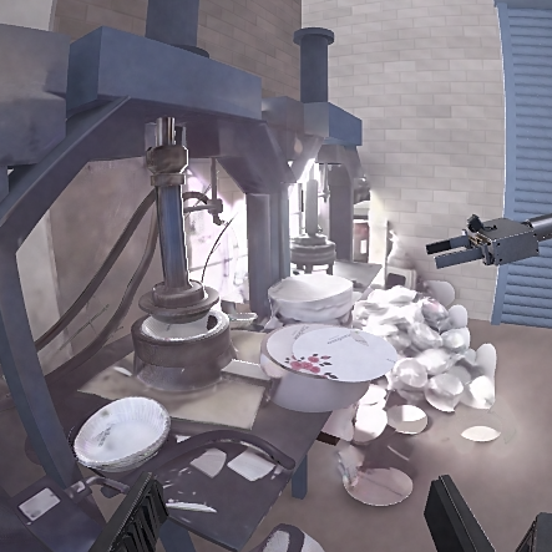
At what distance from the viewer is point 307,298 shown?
86.9cm

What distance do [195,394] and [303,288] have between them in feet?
1.386

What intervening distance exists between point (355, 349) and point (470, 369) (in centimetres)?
122.5

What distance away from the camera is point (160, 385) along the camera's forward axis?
64.5 centimetres

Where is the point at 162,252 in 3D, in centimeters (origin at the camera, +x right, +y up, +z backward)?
(-21.1, 4.2, -66.2)

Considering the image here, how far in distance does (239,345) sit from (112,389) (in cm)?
29.8

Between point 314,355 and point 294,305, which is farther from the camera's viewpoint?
point 294,305

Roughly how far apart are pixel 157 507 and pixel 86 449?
1.656 ft

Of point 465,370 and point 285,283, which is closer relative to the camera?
point 285,283

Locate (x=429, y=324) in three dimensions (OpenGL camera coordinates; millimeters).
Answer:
(796, -264, -1804)

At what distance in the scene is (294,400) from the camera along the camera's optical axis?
0.624 meters

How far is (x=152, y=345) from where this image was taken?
63.4 cm

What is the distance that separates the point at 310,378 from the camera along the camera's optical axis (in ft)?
1.955

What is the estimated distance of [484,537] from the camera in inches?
3.00

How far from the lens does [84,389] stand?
62.3cm

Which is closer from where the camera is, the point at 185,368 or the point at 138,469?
the point at 138,469

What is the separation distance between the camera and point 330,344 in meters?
0.694
